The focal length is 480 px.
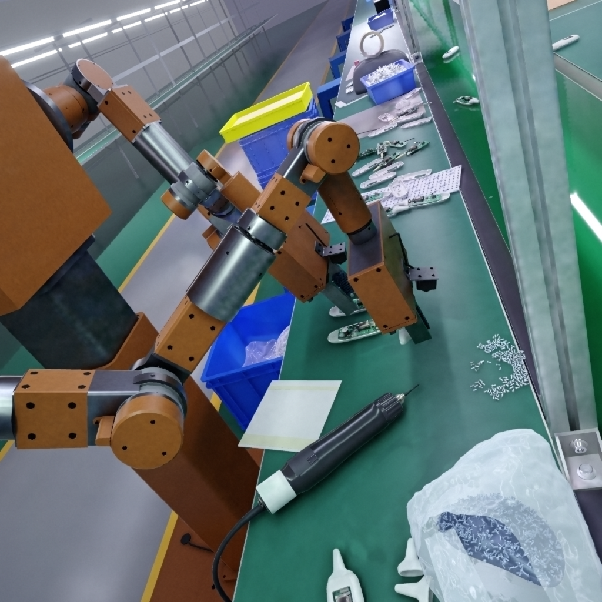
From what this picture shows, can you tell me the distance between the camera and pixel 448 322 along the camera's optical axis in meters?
0.707

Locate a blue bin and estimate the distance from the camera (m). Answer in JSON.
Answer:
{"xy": [399, 80], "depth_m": 1.733}

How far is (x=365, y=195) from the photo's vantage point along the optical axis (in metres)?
1.140

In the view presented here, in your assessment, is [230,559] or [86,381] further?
[230,559]

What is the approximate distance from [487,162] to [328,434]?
769mm

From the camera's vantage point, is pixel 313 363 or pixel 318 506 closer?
pixel 318 506

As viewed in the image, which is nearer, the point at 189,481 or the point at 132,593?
the point at 189,481

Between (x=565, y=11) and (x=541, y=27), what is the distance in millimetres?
1950

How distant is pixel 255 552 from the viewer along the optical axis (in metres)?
0.541

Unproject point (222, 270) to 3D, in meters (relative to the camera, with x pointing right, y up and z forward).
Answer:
(-0.077, 0.030, 0.471)

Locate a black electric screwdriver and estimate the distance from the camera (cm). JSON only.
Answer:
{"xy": [308, 475], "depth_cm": 55.3}

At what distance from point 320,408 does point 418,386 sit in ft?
0.457

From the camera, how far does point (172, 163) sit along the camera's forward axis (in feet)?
2.989

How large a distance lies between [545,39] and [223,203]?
0.542 metres

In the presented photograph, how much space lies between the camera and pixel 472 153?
1.127m

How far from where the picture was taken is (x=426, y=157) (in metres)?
1.222

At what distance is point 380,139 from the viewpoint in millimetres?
1474

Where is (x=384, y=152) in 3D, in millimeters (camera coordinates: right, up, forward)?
(235, 417, 1348)

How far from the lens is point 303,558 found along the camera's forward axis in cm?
51.2

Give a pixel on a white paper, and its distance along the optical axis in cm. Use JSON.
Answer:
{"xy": [293, 415], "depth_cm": 68.3}
